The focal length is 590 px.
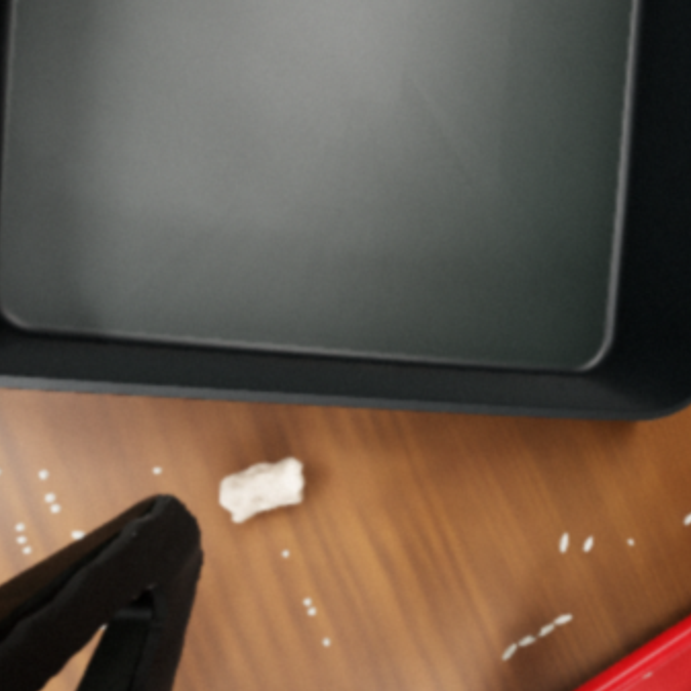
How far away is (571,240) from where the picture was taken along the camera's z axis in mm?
169

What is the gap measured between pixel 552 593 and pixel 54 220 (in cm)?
17.0

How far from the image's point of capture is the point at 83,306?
0.524ft

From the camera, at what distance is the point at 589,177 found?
0.17 metres

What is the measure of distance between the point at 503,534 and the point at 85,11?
176 millimetres

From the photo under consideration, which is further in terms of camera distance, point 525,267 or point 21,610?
point 525,267

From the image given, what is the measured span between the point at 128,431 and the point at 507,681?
0.13 metres

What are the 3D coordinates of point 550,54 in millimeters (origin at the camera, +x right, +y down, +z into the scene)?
(62, -85, 168)

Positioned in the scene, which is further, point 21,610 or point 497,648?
point 497,648

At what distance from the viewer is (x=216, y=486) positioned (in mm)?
165

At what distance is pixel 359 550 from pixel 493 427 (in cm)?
5.2

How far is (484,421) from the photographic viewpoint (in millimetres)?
169

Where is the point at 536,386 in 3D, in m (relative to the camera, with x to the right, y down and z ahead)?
(0.052, 0.011, 0.148)

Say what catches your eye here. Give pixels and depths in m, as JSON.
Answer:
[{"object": "food crumb", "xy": [263, 478], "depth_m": 0.155}]

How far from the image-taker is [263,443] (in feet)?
0.54

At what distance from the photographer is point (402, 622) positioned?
167 millimetres

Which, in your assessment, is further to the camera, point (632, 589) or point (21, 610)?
point (632, 589)

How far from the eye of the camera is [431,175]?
16.6 centimetres
